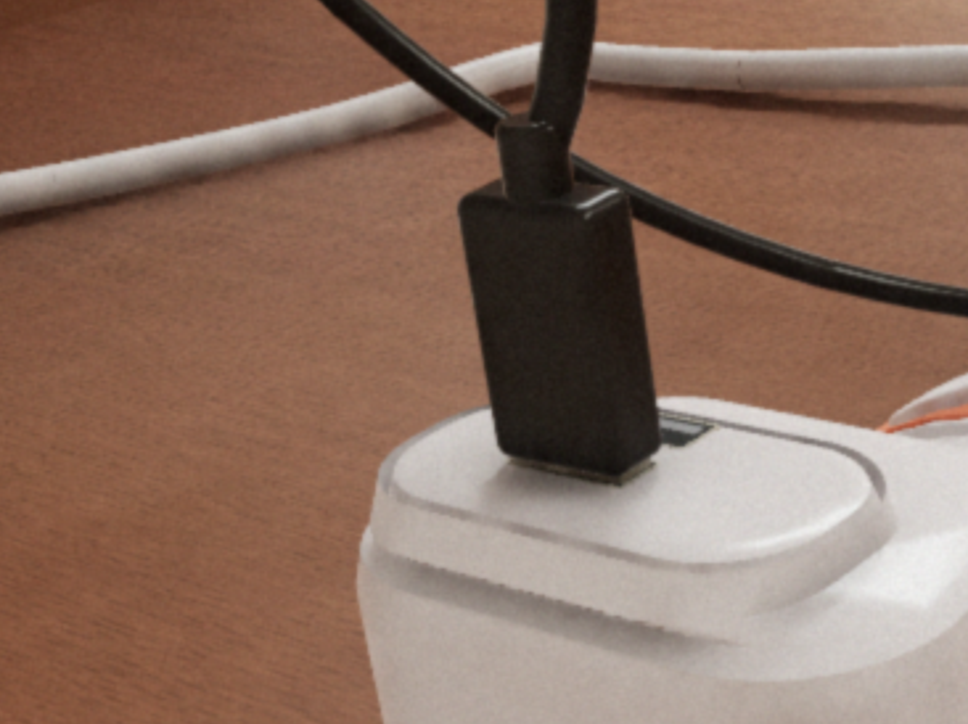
[request] Can the hand, opened 0.03 m, get around the black usb plug at pixel (524, 228)?
[reply] yes
[request] real length of the black usb plug at pixel (524, 228) in m? Roughly is fine.
[reply] about 0.03 m
[request] Tell me the distance between the black charger cable at pixel (562, 22) and the white charger adapter at pixel (681, 680). (Unit: m) Roughly is fine.
[reply] about 0.05 m
